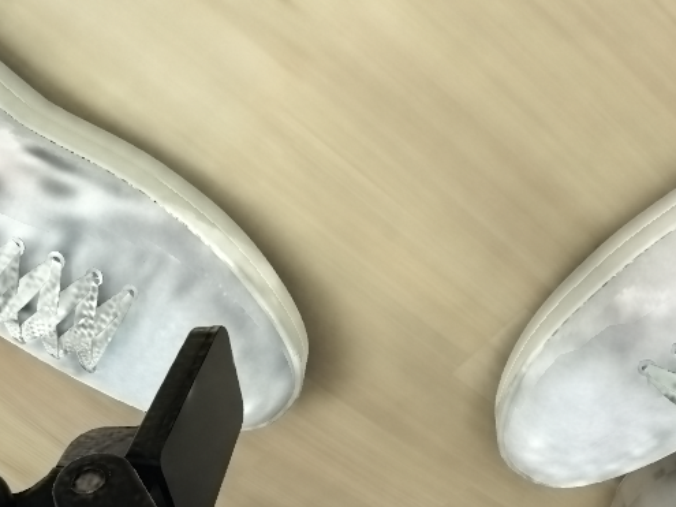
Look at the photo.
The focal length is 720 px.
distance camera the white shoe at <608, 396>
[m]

0.223 m.

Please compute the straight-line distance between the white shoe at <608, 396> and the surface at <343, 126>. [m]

0.125 m.

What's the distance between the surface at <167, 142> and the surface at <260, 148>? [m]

0.033 m.

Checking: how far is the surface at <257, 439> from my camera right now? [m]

0.302 m.

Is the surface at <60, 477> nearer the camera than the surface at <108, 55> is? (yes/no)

Yes.

